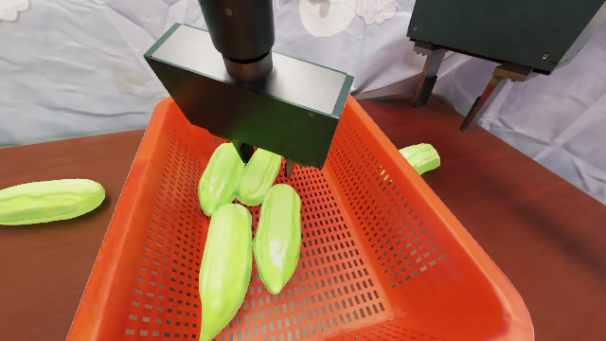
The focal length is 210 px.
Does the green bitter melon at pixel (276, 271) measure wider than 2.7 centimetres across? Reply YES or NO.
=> YES.
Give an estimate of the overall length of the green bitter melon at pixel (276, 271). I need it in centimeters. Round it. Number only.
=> 12
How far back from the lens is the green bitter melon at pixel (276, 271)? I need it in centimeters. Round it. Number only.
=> 20
